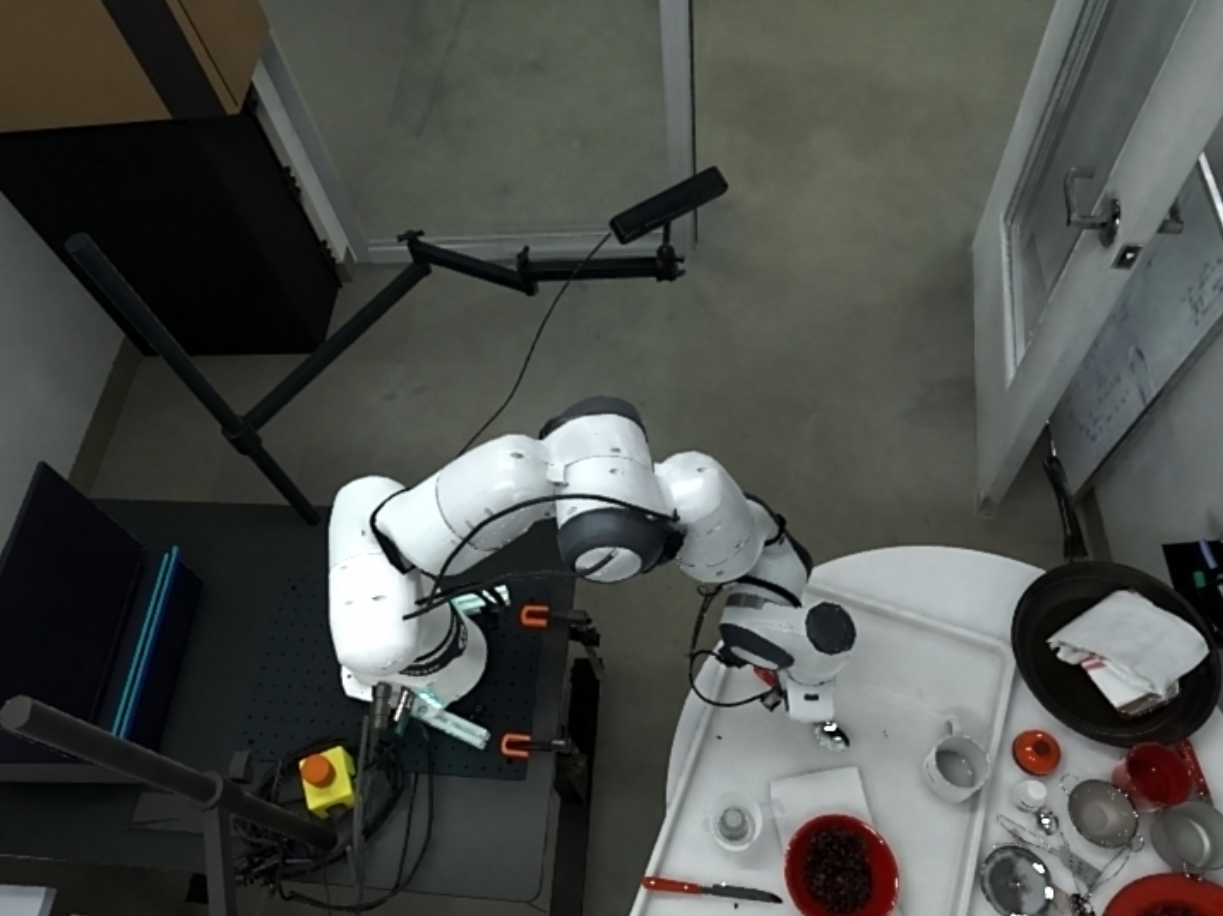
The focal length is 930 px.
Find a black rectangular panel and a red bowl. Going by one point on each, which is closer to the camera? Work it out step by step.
Black rectangular panel: pixel (41, 588), depth ≈ 123.6 cm
Red bowl: pixel (881, 884), depth ≈ 136.5 cm
Compare the depths: 123.6 < 136.5
Closer to the camera: black rectangular panel
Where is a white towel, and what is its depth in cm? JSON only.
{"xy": [1122, 649], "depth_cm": 144.8}
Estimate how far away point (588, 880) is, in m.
2.108
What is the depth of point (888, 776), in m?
1.470
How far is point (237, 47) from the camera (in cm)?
214.1
